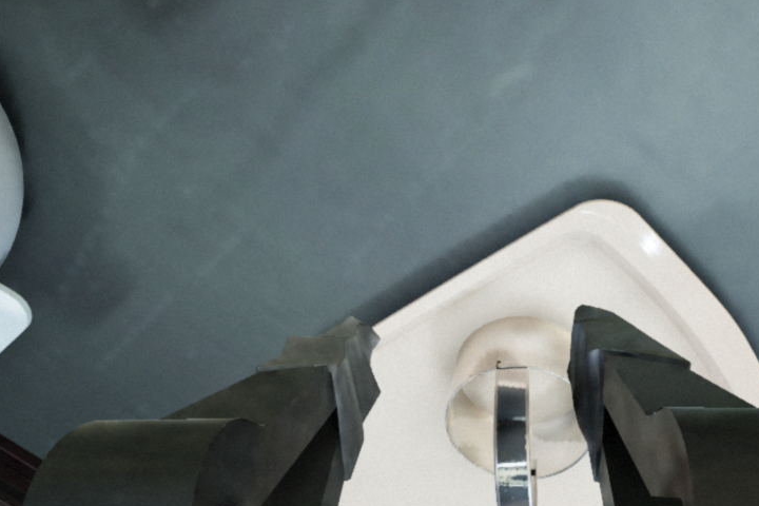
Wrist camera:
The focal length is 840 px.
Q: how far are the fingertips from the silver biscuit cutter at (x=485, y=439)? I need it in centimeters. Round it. The fingertips are 18 cm from the silver biscuit cutter at (x=485, y=439).
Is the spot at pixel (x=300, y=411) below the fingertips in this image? Yes.
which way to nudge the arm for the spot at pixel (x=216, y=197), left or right Left, I think.
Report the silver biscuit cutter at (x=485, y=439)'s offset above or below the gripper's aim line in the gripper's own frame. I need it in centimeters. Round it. The up/down offset of the silver biscuit cutter at (x=485, y=439) from the tool axis, in the tool frame, is 11 cm down.
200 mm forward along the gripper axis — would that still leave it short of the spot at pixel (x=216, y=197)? No
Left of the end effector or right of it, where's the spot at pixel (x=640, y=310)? Pretty sure it's right.
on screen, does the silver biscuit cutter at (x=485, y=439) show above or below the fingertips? The silver biscuit cutter at (x=485, y=439) appears below the fingertips in the 2D image.
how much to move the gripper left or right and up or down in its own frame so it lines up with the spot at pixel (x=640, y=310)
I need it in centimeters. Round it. The in-plane displacement from the gripper axis to the spot at pixel (x=640, y=310) amounts to 6 cm right and 6 cm down.
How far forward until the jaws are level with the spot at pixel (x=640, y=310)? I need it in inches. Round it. Still 6 in.
